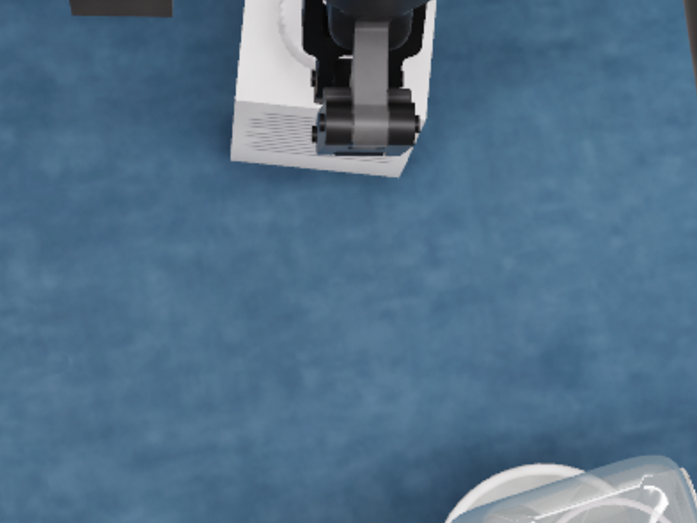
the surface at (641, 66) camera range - 95.3 centimetres.
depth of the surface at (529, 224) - 94.2 centimetres.
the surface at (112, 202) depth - 93.4 centimetres.
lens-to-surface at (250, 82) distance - 83.2 centimetres.
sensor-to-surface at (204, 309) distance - 93.1 centimetres.
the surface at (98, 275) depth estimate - 93.0 centimetres.
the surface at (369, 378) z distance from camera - 93.1 centimetres.
